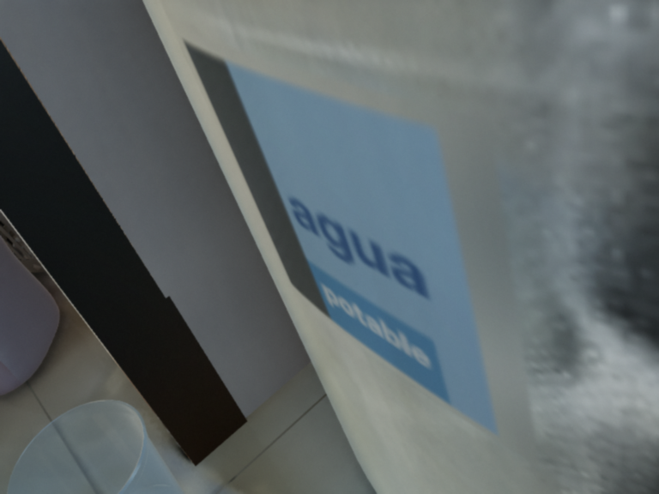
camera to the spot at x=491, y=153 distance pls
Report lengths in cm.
16.4 centimetres
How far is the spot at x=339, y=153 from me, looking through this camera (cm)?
21.9 centimetres
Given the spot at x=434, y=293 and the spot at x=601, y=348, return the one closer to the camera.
the spot at x=601, y=348
